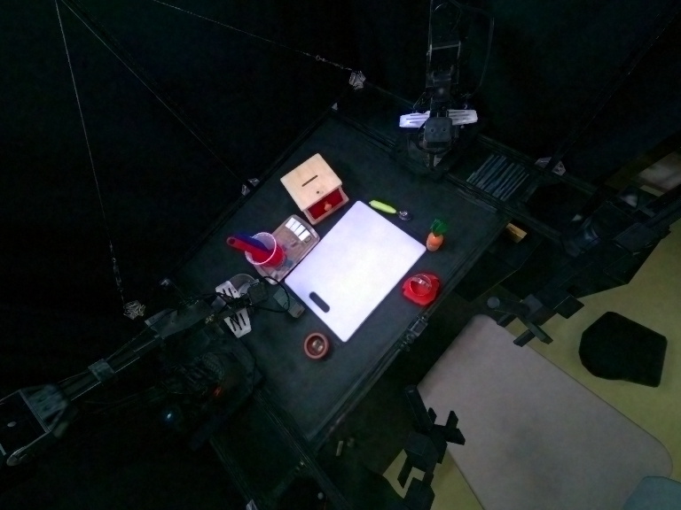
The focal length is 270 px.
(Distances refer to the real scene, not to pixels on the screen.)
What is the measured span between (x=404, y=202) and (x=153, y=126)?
2.343 feet

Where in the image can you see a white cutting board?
(373, 266)

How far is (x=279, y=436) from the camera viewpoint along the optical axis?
709 millimetres

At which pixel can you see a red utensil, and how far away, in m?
[239, 244], 0.752 m

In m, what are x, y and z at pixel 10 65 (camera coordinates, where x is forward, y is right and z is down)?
(0.460, -0.573, -0.328)

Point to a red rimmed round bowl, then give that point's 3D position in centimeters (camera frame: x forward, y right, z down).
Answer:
(319, 349), at (74.7, -5.9, 26.6)

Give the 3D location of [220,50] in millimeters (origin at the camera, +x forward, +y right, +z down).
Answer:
(669, -303, -518)

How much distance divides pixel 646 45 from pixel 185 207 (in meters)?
1.114

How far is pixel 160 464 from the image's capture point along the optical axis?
2.022ft

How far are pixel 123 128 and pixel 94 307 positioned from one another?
1.819ft

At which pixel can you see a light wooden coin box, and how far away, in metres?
[319, 193], 0.800 metres

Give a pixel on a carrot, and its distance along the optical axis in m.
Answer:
(441,227), 0.670 m

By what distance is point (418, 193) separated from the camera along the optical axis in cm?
84.7

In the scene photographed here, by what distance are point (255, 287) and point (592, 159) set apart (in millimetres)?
943

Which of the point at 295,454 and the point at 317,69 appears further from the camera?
the point at 317,69

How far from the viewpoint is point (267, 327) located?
81.7cm

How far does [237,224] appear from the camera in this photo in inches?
38.34

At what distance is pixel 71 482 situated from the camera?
1.709ft

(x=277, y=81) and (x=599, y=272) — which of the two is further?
(x=277, y=81)

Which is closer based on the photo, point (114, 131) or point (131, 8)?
point (131, 8)

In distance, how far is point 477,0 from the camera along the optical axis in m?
0.600

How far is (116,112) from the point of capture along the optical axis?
0.597 metres

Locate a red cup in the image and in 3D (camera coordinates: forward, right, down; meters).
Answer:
[277, 258], at (0.802, -0.189, 0.009)
